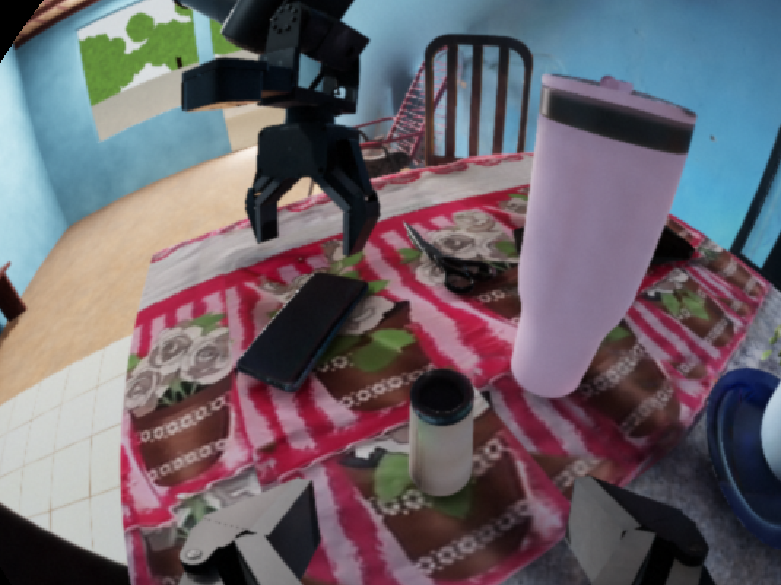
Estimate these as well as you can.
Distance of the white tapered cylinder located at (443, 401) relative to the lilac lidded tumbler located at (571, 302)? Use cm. 9.7
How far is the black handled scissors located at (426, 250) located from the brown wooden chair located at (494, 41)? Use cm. 92.9
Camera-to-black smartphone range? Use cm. 35.7
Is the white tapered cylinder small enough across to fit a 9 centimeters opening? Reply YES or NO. YES
